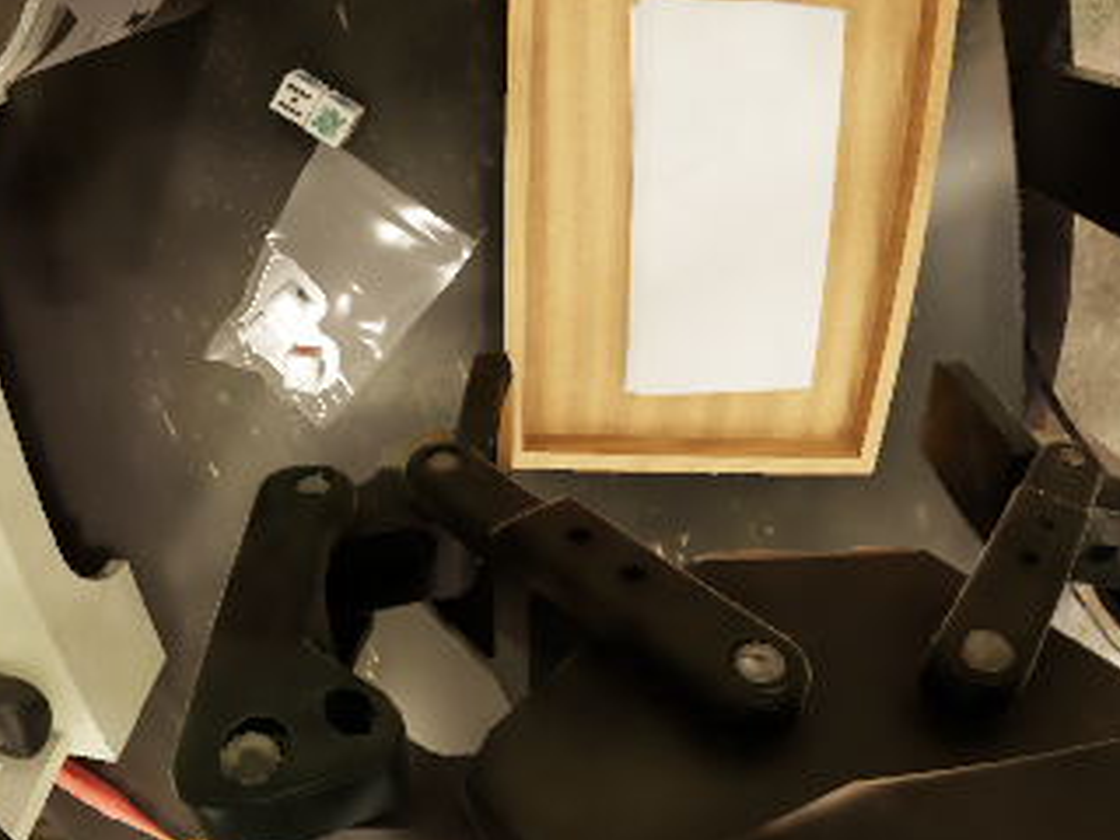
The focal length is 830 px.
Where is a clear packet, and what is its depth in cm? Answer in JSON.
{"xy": [327, 292], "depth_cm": 33.1}
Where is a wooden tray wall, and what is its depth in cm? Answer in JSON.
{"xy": [778, 449], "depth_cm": 36.8}
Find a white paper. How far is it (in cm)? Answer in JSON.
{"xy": [754, 155], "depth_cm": 31.2}
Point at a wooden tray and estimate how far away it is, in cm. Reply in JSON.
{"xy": [565, 124], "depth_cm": 31.1}
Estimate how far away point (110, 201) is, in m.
0.326
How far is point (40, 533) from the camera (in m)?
0.334
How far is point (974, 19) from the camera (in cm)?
29.7
